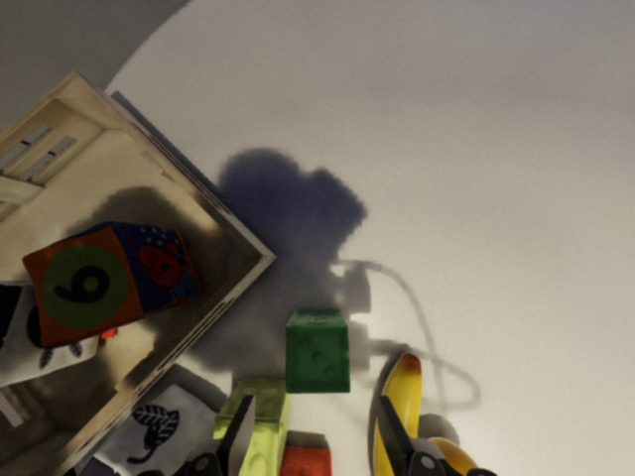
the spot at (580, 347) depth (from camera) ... 20.7 cm
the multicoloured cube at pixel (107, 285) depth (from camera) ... 14.1 cm
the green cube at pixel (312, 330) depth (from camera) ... 16.4 cm
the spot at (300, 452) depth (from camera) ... 19.5 cm
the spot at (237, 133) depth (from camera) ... 24.1 cm
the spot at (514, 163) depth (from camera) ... 23.2 cm
